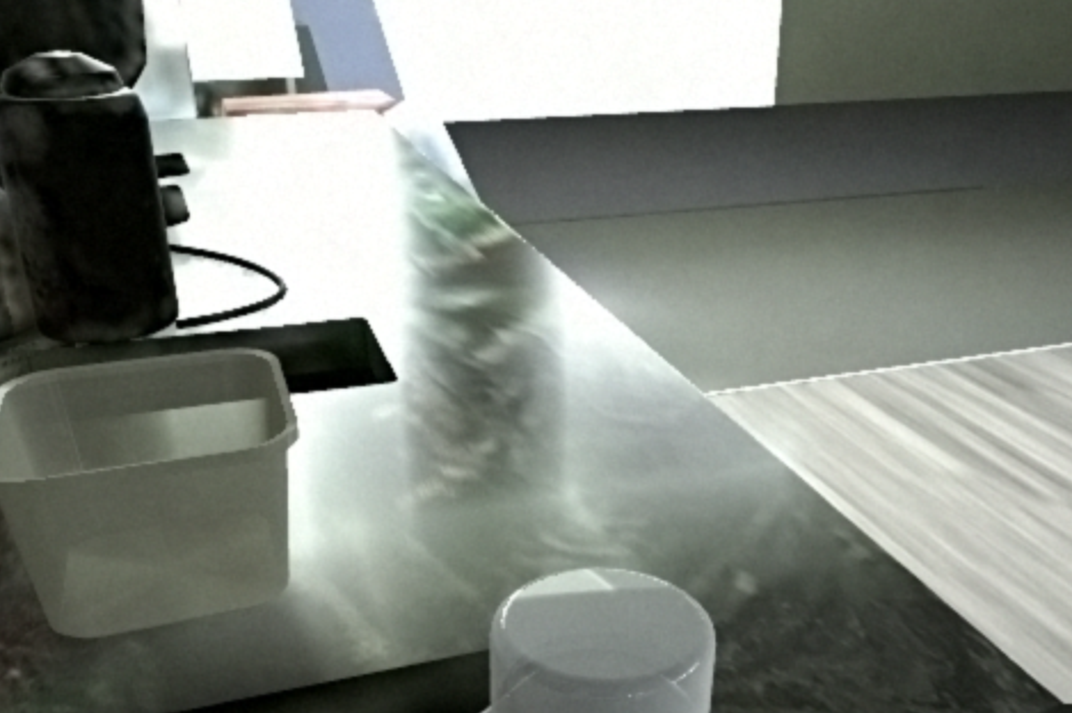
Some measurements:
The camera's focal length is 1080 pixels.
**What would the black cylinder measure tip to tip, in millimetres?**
Around 192 millimeters long.

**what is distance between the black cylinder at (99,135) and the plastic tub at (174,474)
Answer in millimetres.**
It's about 399 millimeters.

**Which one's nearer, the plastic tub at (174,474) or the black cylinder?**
the plastic tub

